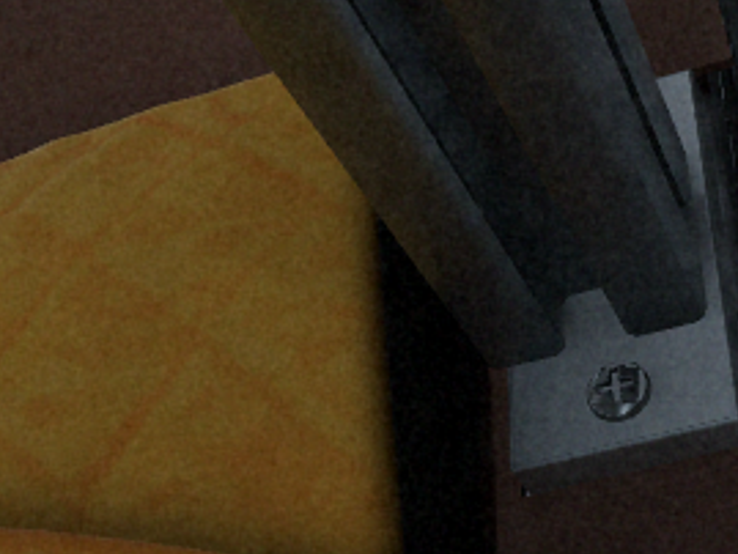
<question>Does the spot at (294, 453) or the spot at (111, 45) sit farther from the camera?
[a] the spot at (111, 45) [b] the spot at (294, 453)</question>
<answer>[a]</answer>
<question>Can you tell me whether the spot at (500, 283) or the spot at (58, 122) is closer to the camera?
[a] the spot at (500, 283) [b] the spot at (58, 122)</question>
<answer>[a]</answer>
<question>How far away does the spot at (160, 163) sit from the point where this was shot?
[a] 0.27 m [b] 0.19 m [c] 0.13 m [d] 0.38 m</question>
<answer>[a]</answer>
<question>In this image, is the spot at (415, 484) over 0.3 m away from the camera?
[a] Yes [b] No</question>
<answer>[b]</answer>
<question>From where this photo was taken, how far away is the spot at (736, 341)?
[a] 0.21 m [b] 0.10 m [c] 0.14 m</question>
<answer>[a]</answer>
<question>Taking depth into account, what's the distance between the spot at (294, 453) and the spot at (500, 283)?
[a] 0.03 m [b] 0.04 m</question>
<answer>[b]</answer>
